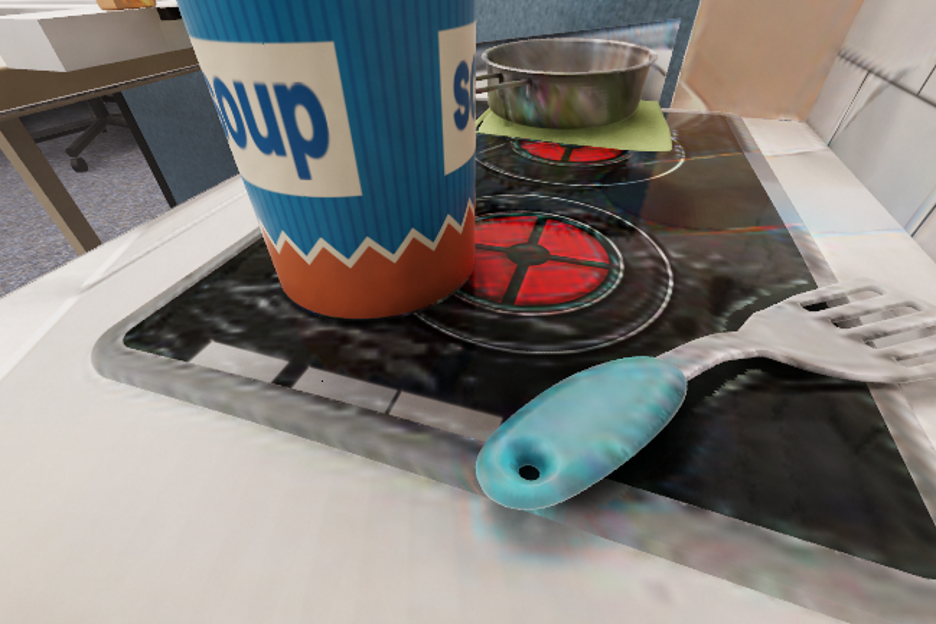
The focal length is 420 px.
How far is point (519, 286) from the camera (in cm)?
12.6
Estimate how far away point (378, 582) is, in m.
0.07
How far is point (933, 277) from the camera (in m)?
0.13
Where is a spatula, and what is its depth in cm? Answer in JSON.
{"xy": [593, 417], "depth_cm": 7.7}
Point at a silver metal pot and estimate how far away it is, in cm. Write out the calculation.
Pixel: (518, 77)
Edges: (487, 83), (644, 83)
Size in pixels = 644 - 487 = 157 px
Actual size ≈ 8.6 cm
Depth = focal length · actual size / size in pixels = 420 · 8.6 / 157 = 23.0 cm
